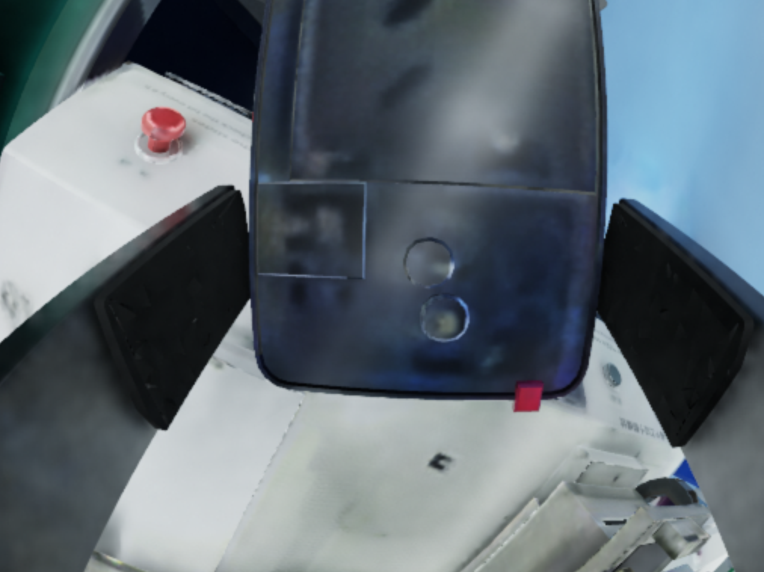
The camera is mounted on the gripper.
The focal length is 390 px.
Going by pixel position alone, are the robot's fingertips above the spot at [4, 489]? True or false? True.
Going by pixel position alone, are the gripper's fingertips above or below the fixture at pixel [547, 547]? In the photo, the gripper's fingertips are above the fixture at pixel [547, 547].
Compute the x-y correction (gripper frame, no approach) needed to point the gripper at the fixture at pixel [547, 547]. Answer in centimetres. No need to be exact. In the tool frame, pointing the fingers straight at the fixture at pixel [547, 547] calls for a shift of 8 centimetres right and 21 centimetres down.
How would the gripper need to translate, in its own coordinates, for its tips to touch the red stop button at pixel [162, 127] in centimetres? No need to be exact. Looks like 12 centimetres left, 2 centimetres up and 8 centimetres forward.
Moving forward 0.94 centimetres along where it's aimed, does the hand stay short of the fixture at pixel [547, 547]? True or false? true
